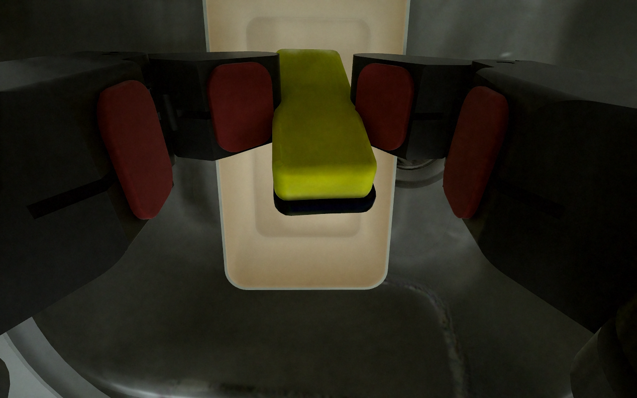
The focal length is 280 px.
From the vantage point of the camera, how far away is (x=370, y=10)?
230 millimetres

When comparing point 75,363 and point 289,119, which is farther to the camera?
point 75,363

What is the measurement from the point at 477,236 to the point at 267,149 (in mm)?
236

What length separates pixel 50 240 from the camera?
0.055m

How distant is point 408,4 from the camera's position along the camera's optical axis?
16.9cm

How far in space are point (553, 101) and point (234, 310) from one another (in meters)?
0.259

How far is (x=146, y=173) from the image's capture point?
0.075m

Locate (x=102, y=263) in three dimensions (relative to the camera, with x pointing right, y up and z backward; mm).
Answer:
(-50, -15, -65)

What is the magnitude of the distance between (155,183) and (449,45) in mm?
286

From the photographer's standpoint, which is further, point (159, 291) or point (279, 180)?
point (159, 291)

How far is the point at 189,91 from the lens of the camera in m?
0.103

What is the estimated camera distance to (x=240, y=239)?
9.59 inches

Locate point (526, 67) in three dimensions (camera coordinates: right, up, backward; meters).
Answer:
(0.065, 0.041, -0.087)

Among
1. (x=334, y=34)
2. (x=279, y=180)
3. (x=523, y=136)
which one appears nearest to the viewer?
(x=523, y=136)

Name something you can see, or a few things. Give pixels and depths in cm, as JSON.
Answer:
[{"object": "yellow sponge", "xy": [325, 181], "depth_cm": 10.9}]

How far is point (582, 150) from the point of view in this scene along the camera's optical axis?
0.164 feet

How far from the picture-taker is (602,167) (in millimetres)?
48

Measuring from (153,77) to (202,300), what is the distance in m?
0.209
